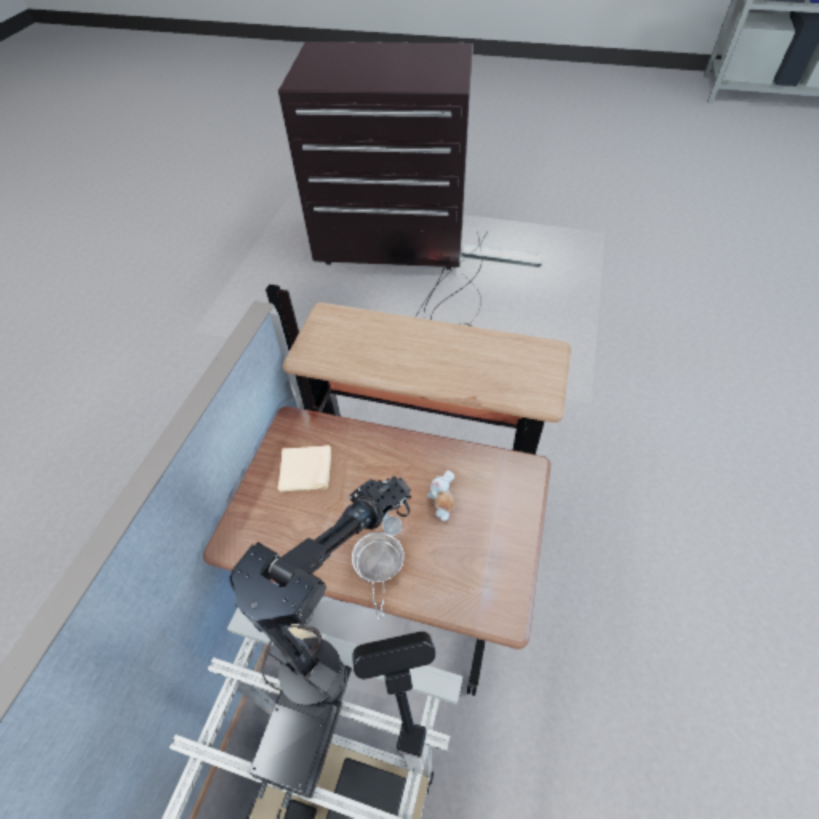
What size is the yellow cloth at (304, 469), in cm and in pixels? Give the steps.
Actual size ≈ 10.5 cm
Edges: (280, 469), (329, 469)
Size in the image = 329 - 280 = 49 px
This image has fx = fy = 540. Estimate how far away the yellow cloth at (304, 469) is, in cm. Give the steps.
Distance = focal length * actual size / size in the image = 540 * 10.5 / 49 = 115.7 cm
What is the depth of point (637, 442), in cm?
193.9
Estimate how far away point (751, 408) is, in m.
2.015
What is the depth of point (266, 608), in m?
0.598
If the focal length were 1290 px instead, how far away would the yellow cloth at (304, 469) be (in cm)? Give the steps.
Distance = focal length * actual size / size in the image = 1290 * 10.5 / 49 = 276.4 cm
